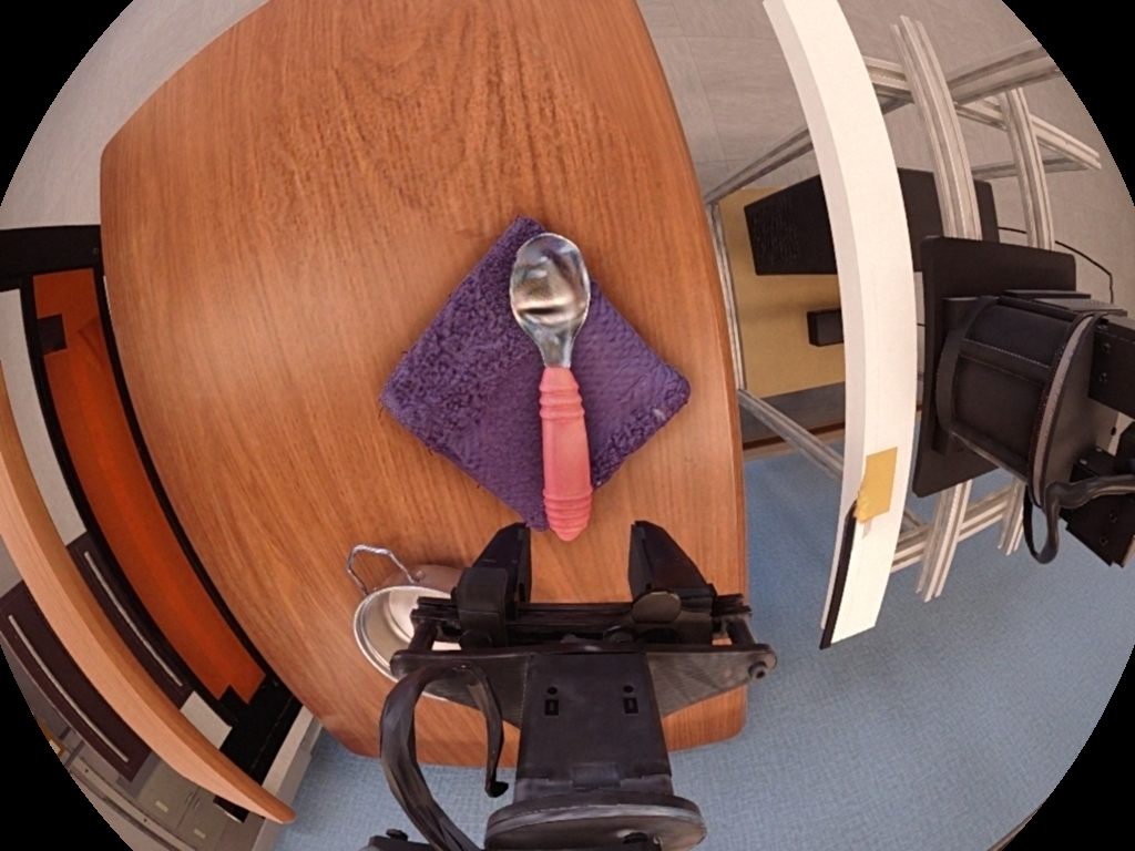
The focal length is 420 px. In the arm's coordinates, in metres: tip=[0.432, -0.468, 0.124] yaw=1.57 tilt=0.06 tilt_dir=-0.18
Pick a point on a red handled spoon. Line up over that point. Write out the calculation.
Red handled spoon: pixel (546, 309)
Where the gripper would land: (579, 513)
Gap right in the picture ~ -0.013 m
Gap up in the picture ~ 0.085 m
Picture right, in the arm's axes = (cos(yaw), sin(yaw)) = (cos(1.57), sin(1.57)) = (0.001, 1.000)
Picture up, in the arm's axes = (-sin(yaw), cos(yaw)) = (-1.000, 0.001)
Move = gap right * picture right + gap up * picture up = -0.013 * (0.001, 1.000) + 0.085 * (-1.000, 0.001) = (-0.085, -0.013) m
Goal = tip + move = (0.432, -0.468) + (-0.085, -0.013) = (0.347, -0.481) m
Distance to move = sqrt((-0.085)**2 + (-0.013)**2) = 0.086 m
Already lined up (within 0.02 m)? 0.086 >= 0.02, so no
